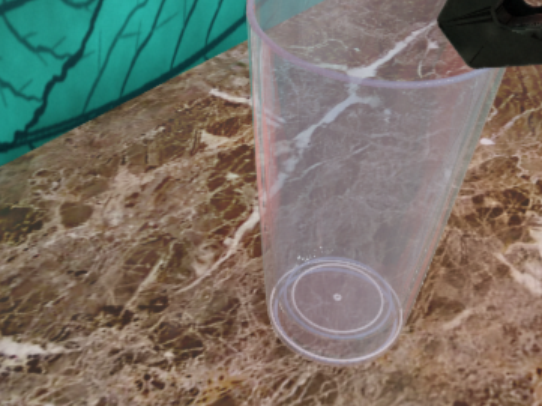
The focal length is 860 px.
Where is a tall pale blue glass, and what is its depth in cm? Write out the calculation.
Position in the image: (365, 182)
Edge pixels: (255, 163), (474, 150)
Apparent span = √((474 - 255)² + (163 - 150)²) = 219 px
Real span ≈ 7.0 cm
Depth = focal length · real span / apparent span = 860 · 7.0 / 219 = 27.5 cm
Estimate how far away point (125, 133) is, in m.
0.447
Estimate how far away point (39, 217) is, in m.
0.396
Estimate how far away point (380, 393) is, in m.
0.327
